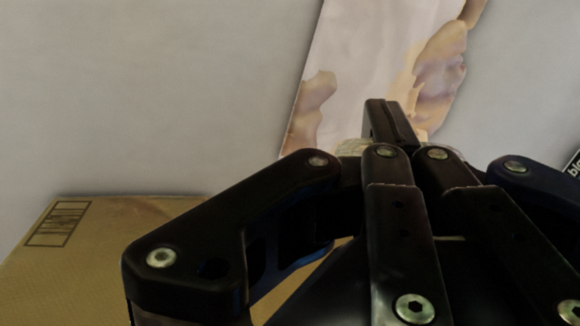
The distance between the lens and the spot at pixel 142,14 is 43.0 cm.
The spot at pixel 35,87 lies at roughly 46.3 cm from the camera.
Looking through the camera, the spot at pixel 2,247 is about 55.7 cm away.
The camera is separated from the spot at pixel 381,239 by 8.4 cm.
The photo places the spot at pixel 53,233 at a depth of 46.0 cm.
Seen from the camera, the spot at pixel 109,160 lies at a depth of 50.2 cm.
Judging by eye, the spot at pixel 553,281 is 7.8 cm from the camera.
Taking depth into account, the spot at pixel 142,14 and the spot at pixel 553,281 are 42.2 cm apart.
